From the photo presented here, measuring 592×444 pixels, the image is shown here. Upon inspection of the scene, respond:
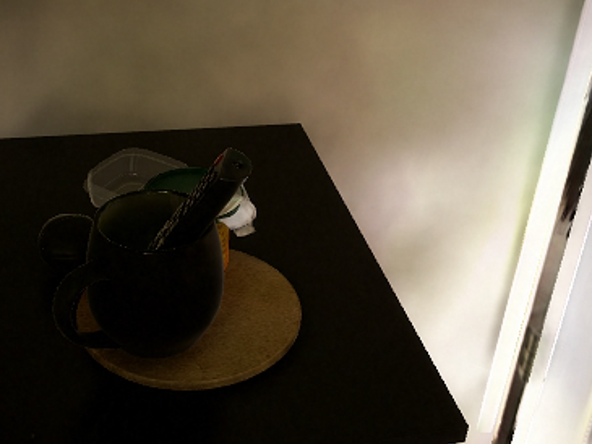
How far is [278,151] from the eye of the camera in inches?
40.43

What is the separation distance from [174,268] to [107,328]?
76 millimetres

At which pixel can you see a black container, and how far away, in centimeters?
(169, 316), 67.0 centimeters

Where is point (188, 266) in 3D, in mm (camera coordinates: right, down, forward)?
(-77, 32, 661)

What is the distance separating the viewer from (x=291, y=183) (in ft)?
3.183

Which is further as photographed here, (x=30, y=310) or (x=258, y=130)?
(x=258, y=130)

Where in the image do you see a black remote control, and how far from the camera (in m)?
(190, 209), 0.657 m

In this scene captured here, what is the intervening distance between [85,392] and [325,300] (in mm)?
223

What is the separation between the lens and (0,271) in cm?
81.1

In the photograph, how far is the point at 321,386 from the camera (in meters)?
0.718

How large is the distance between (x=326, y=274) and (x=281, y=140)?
258 mm

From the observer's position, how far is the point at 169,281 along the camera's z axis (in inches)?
25.88

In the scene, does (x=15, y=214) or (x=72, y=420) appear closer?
(x=72, y=420)

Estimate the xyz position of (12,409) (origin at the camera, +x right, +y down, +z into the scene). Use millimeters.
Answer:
(-206, 136, 677)

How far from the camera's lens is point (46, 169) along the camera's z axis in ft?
3.144

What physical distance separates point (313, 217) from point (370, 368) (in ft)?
0.727

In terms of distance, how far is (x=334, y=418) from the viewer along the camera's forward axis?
27.17 inches

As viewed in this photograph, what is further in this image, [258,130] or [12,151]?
[258,130]

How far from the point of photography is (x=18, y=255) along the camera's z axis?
0.832 m
